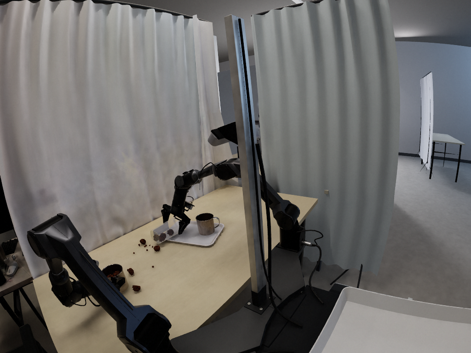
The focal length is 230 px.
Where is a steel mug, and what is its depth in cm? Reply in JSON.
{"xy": [205, 228], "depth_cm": 101.8}
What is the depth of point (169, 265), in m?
0.831
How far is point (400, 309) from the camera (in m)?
0.447
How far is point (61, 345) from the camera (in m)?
0.410
